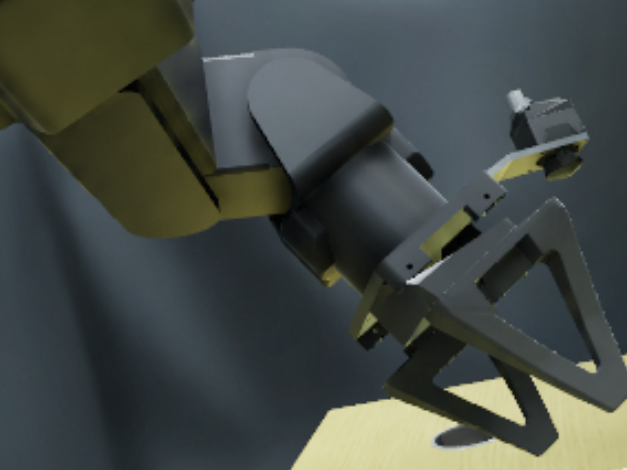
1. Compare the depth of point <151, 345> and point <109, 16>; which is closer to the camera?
point <109, 16>
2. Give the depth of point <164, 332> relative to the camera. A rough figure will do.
approximately 4 feet
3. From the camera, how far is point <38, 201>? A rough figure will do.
approximately 4 feet
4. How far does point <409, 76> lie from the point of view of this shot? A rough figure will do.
approximately 4 feet
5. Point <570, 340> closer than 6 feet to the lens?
yes
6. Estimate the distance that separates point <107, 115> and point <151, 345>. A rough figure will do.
approximately 3 feet
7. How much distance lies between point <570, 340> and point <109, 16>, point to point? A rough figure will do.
approximately 3 feet
